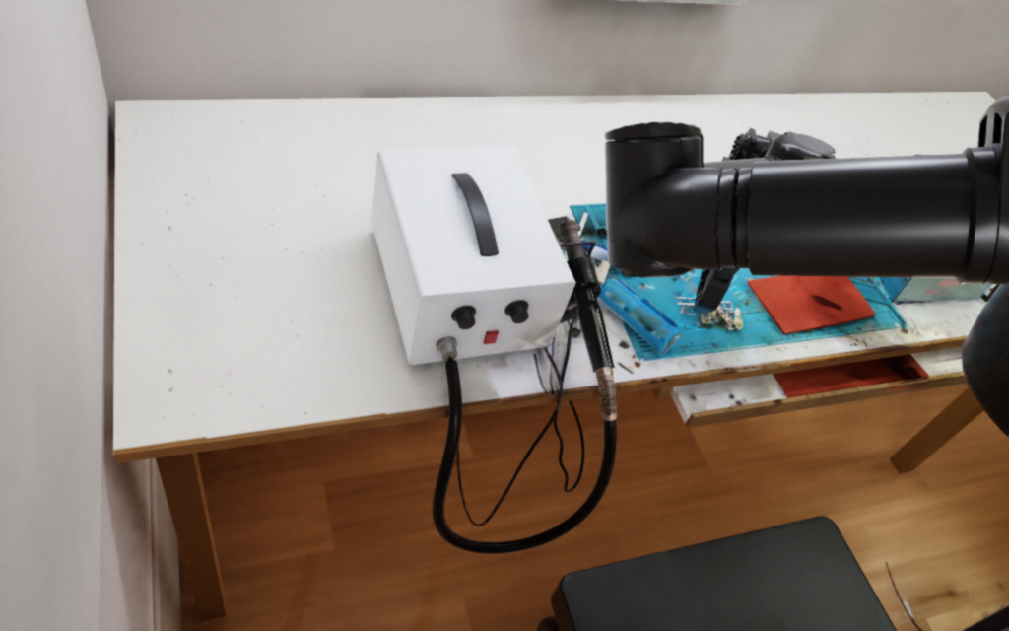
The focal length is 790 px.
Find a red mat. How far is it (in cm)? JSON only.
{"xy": [820, 300], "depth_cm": 118.2}
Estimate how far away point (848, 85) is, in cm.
160.4
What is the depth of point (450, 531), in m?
1.032
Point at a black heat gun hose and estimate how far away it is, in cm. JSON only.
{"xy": [605, 390], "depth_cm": 92.4}
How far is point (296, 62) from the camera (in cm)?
121.4
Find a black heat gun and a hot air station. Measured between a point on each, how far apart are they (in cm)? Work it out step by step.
Black heat gun: pixel (595, 339), depth: about 92.8 cm
Hot air station: pixel (442, 269), depth: about 89.1 cm
Gap across the image: about 19.4 cm
Depth gap = 92.8 - 89.1 = 3.7 cm
Total distance = sqrt(gap across the image^2 + depth gap^2) = sqrt(19.4^2 + 3.7^2) = 19.7 cm
